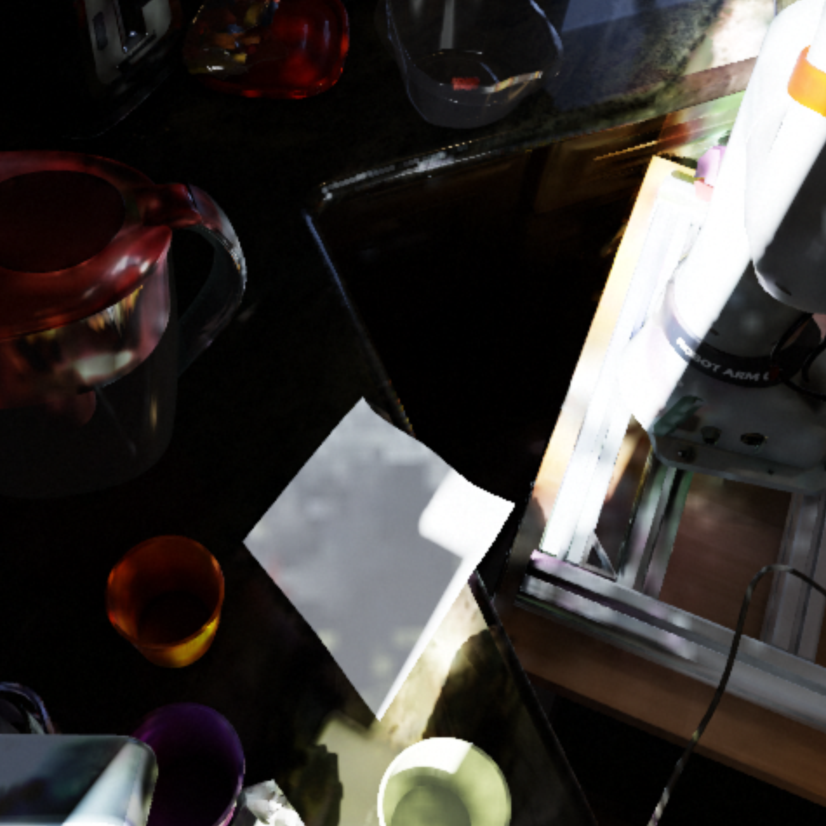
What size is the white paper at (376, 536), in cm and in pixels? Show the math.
True size ≈ 17.0 cm
Endpoints: (313, 628), (435, 453)
Apparent size = sqrt((435 - 313)^2 + (628 - 453)^2) = 213 px
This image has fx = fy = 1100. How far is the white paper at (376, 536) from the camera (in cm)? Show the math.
Depth = focal length * true size / apparent size = 1100 * 17.0 / 213 = 87.8 cm
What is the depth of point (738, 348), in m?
0.893
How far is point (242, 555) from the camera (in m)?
0.840
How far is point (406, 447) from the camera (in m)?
0.903
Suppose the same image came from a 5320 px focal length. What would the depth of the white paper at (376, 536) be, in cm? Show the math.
Depth = focal length * true size / apparent size = 5320 * 17.0 / 213 = 424.6 cm
